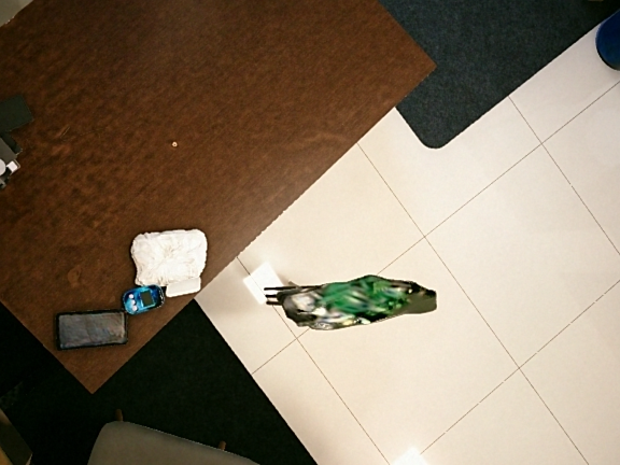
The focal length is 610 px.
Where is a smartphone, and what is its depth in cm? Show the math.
Position in the image: (86, 323)
Endpoints: (56, 331), (128, 327)
Size in pixels = sqrt((128 - 56)^2 + (331 - 327)^2) = 72 px
Physical size ≈ 15.0 cm
Depth = focal length * physical size / size in pixels = 610 * 15.0 / 72 = 127.1 cm
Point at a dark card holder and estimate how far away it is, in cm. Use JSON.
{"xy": [19, 114], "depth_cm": 130.6}
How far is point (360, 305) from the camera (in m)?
1.37
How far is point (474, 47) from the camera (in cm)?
229.5
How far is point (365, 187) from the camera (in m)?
2.20
